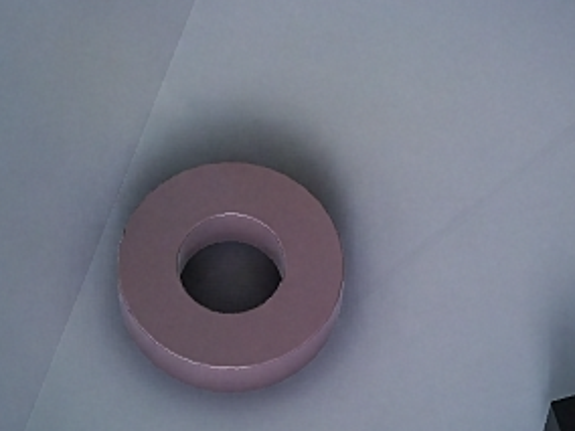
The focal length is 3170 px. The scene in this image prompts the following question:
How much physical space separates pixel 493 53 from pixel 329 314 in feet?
0.328

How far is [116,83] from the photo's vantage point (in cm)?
86.6

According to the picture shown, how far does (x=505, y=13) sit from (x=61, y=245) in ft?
0.469

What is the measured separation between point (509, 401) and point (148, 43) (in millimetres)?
142

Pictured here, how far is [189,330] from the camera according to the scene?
826mm

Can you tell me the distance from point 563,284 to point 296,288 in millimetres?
75

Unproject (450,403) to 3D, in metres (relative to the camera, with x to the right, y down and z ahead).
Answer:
(0.043, 0.050, 0.838)

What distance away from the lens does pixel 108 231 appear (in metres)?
0.857

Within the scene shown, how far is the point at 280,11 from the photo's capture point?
2.905 feet

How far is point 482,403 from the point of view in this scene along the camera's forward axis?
2.751 feet

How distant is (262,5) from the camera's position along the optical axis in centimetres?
88.6

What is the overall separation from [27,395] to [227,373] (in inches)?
2.13

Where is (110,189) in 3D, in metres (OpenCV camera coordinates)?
(-0.048, -0.007, 0.860)

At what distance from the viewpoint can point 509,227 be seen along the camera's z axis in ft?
2.820

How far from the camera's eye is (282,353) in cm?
82.4

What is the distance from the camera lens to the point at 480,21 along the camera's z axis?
2.906 ft

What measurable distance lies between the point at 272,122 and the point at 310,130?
11 mm

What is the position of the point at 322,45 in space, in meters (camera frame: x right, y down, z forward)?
(0.010, -0.047, 0.881)
